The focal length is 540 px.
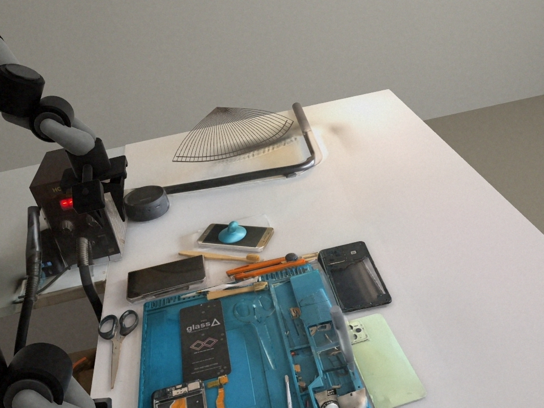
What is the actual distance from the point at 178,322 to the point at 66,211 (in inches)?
12.24

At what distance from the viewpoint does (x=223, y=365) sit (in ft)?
2.58

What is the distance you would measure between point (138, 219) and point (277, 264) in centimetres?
36.8

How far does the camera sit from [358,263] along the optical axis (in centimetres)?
93.4

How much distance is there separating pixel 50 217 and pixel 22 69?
315 mm

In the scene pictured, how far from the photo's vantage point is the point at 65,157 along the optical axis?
1049 mm

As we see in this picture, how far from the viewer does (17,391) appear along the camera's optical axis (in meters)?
0.48

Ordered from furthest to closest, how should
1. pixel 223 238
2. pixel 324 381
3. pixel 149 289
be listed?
pixel 223 238 → pixel 149 289 → pixel 324 381

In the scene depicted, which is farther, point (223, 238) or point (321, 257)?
point (223, 238)

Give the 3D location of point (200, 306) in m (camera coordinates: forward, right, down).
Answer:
(0.904, -0.120, 0.170)

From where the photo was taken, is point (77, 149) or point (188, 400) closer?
point (188, 400)

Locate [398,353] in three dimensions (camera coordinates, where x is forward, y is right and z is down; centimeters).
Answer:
(75.7, 17.6, 20.8)

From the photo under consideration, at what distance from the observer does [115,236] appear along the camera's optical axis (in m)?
1.04

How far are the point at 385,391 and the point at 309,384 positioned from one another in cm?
10.1

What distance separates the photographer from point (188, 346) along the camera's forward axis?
2.725 ft

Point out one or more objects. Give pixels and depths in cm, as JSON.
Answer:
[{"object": "round black speaker", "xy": [147, 200], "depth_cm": 117.0}, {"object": "black replacement screen", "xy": [198, 350], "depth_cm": 81.9}, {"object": "orange utility knife", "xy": [279, 263], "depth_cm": 96.0}, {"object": "light green phone back cover", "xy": [378, 350], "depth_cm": 76.6}, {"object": "black phone", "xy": [194, 278], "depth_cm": 95.4}]

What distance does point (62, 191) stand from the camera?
2.768ft

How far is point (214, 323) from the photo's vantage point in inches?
34.01
